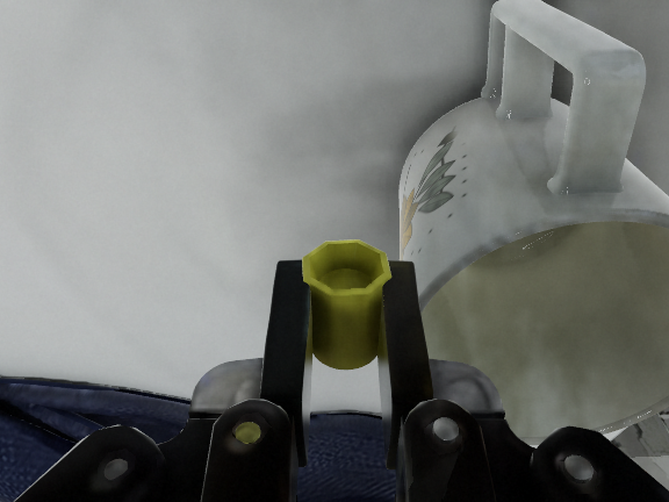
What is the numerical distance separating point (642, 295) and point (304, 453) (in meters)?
0.142

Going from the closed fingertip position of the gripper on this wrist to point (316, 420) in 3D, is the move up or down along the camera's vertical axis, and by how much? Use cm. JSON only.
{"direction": "down", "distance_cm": 8.3}

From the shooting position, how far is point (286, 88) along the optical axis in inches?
8.17

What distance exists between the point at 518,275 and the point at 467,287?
0.023 meters

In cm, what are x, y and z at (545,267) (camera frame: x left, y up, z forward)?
(-8.5, -0.7, 23.5)

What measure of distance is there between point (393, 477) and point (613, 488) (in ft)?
0.897

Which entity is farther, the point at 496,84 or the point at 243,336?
the point at 243,336

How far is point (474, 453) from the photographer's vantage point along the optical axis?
0.278 ft

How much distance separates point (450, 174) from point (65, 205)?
156 millimetres

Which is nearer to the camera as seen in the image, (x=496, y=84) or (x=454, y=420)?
(x=454, y=420)

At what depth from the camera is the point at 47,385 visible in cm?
30.0

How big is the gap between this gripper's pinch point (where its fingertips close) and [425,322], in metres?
0.078

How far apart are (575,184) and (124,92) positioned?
0.504ft

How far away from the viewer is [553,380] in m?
0.203

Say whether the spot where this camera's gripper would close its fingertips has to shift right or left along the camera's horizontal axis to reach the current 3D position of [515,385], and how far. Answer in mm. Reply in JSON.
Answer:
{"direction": "right", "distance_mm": 61}

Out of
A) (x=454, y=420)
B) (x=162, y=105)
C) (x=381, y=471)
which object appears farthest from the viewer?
(x=381, y=471)

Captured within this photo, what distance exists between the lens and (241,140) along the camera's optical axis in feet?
0.721

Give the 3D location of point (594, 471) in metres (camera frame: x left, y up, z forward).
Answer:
(-0.037, -0.031, 0.083)

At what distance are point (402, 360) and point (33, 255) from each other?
0.208m

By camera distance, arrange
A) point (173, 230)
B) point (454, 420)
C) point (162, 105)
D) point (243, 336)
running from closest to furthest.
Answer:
point (454, 420) < point (162, 105) < point (173, 230) < point (243, 336)

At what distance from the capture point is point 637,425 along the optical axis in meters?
1.204

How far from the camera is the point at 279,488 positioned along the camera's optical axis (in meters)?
0.080

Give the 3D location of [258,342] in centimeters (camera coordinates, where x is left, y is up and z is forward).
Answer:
(3.8, -4.5, 29.0)

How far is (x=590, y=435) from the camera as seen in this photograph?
0.284 ft

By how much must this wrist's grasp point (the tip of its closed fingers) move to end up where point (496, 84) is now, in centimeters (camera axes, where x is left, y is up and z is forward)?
(-5.3, 6.7, 7.0)

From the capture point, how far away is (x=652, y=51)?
201mm
